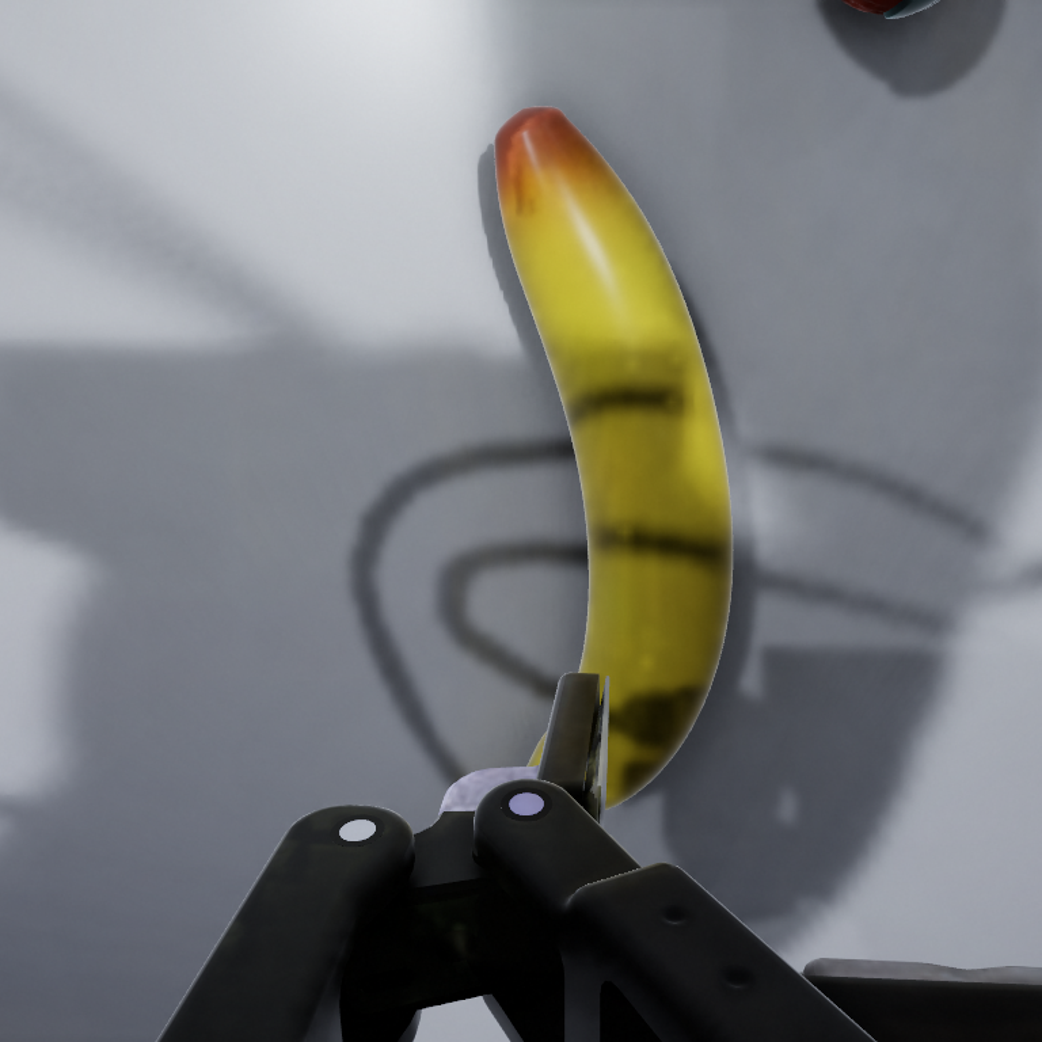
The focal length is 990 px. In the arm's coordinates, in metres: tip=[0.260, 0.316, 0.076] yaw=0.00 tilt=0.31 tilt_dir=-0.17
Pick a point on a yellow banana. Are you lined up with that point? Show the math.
Yellow banana: pixel (642, 472)
Where the gripper would land: (695, 568)
Offset right in the picture ≈ -0.013 m
Offset up in the picture ≈ 0.024 m
Picture right, in the arm's axes = (cos(yaw), sin(yaw)) = (cos(0.00), sin(0.00)) = (1.000, 0.000)
Picture up, in the arm's axes = (-sin(yaw), cos(yaw)) = (0.000, 1.000)
Move = offset right × picture right + offset up × picture up = -0.013 × (1.000, 0.000) + 0.024 × (0.000, 1.000) = (-0.013, 0.024) m
New position = tip + move = (0.260, 0.316) + (-0.013, 0.024) = (0.247, 0.340) m
Distance to move = √((-0.013)² + 0.024²) = 0.027 m
Lined up (within 0.02 m)? 0.027 ≥ 0.02, so no
